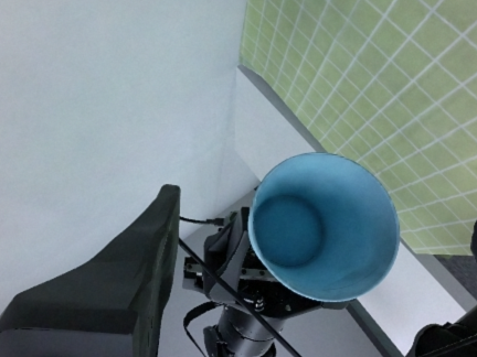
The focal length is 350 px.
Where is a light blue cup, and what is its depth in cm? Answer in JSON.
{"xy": [316, 211], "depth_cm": 25.7}
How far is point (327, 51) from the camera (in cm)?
56.0
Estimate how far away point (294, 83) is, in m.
0.716
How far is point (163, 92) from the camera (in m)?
0.794
